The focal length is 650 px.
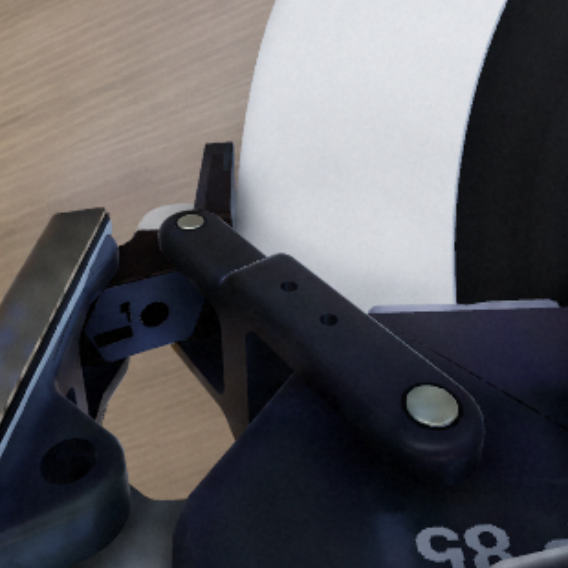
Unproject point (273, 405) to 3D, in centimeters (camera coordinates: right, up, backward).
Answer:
(-0.1, -1.4, -8.9)

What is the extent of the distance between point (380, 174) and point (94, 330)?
61 millimetres

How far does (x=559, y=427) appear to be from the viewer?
85mm

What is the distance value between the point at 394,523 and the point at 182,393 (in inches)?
7.52

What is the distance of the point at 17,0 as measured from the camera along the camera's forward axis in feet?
0.821

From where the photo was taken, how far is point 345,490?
79mm

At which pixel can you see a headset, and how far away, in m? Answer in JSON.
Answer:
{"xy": [455, 125], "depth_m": 0.125}

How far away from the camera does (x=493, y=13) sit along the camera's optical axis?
12.2 centimetres

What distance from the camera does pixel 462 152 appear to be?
12.9 centimetres

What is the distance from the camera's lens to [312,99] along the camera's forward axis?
133mm

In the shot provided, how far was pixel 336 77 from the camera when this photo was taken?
0.432 ft

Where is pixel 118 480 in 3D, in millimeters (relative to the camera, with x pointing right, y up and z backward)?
(-18, -20, -78)

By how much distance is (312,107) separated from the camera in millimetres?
134

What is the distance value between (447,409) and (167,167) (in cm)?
19.1
